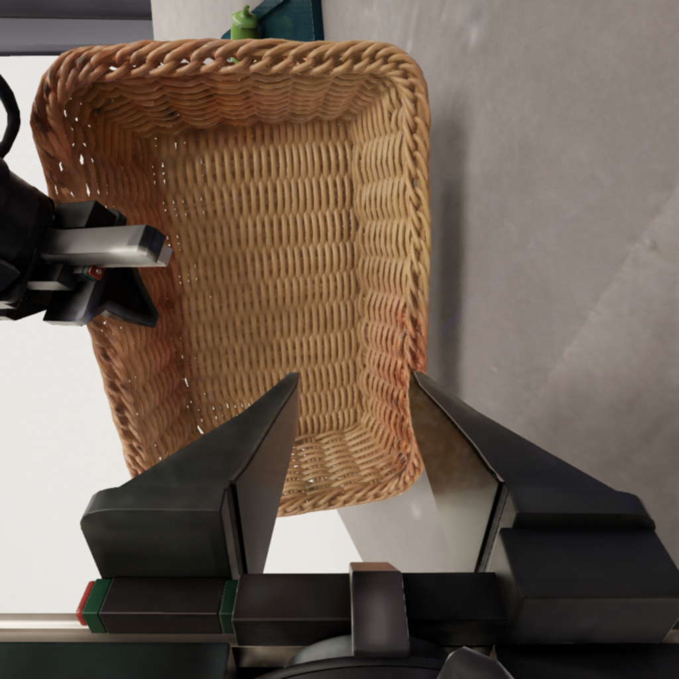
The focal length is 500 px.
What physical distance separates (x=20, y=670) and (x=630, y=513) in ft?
0.38

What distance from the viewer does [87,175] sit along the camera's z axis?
263 millimetres

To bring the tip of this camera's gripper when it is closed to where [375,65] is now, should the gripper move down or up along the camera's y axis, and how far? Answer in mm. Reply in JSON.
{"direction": "up", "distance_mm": 152}

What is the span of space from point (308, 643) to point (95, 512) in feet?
0.15

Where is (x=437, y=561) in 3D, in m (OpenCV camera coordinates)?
(0.090, 0.205, 0.464)

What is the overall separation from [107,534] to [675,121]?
247mm

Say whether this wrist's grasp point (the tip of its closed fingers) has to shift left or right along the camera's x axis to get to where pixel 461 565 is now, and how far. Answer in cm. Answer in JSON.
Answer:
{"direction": "right", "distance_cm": 2.5}

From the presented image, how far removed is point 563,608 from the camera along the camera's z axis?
85 mm

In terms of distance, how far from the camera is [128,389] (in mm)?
300

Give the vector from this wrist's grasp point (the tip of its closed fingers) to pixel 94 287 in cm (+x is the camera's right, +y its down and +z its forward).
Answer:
(-11.9, -3.8, 6.2)

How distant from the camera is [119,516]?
91mm

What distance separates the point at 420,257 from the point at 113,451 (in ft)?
1.82

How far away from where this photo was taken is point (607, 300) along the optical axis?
251 millimetres

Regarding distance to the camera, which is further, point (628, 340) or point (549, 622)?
point (628, 340)

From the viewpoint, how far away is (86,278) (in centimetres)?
23.2

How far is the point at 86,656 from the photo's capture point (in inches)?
3.67

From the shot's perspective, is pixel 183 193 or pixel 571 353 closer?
pixel 571 353

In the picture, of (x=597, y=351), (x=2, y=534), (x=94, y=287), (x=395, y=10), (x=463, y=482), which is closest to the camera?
(x=463, y=482)

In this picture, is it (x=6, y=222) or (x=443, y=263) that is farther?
(x=443, y=263)

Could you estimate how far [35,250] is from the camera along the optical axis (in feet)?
0.72

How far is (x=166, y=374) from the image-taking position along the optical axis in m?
0.33

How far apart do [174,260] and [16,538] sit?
0.47m

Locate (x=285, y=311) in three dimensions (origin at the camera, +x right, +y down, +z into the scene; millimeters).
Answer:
(-37, -19, 345)

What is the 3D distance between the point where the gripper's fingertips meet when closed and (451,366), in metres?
0.22

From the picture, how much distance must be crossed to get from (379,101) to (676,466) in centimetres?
24.2

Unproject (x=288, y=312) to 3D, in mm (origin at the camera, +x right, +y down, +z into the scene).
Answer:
(-36, -19, 348)

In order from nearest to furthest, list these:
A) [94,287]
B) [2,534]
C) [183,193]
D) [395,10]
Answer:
[94,287]
[183,193]
[395,10]
[2,534]
